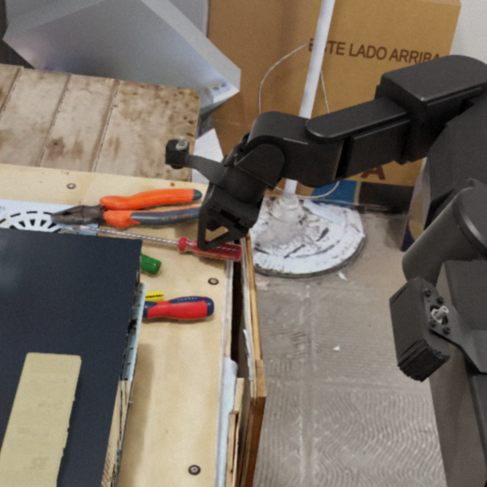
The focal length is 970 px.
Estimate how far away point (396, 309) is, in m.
0.850
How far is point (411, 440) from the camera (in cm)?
238.6
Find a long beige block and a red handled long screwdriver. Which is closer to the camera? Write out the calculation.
Long beige block: at (44, 446), depth ~ 77.8 cm
Red handled long screwdriver: at (218, 252), depth ~ 128.4 cm
Compare the depths: 77.8 < 128.4
Answer: long beige block
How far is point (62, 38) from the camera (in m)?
2.341
